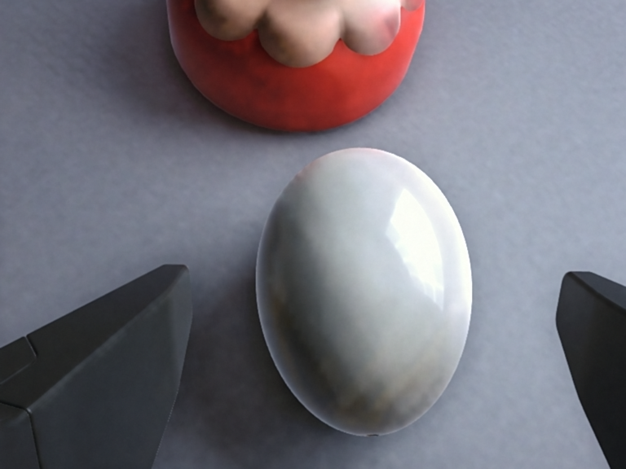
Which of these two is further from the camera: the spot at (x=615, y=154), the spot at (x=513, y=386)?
spot at (x=615, y=154)

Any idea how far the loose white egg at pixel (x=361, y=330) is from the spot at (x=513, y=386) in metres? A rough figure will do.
0.05

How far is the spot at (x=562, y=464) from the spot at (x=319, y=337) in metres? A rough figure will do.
0.07

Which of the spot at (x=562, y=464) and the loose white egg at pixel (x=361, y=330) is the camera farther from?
spot at (x=562, y=464)

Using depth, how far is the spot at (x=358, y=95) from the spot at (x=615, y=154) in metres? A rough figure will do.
0.07

